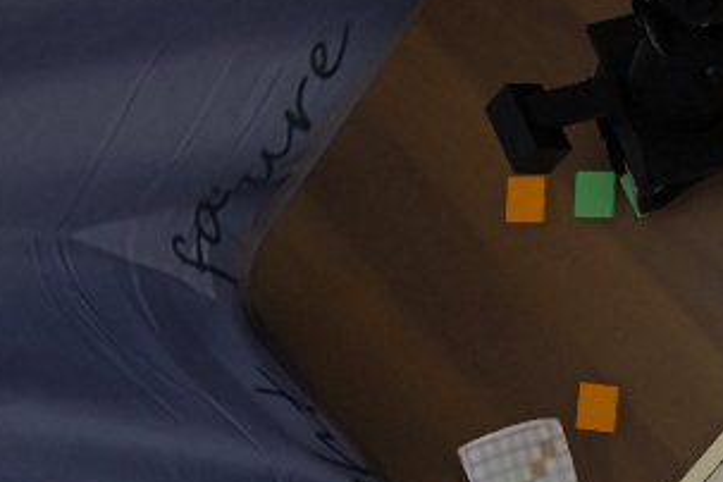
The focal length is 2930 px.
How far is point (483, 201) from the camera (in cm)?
170.3
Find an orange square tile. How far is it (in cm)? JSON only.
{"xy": [602, 411], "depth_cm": 164.4}
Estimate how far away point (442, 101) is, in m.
1.723
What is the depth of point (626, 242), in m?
1.645
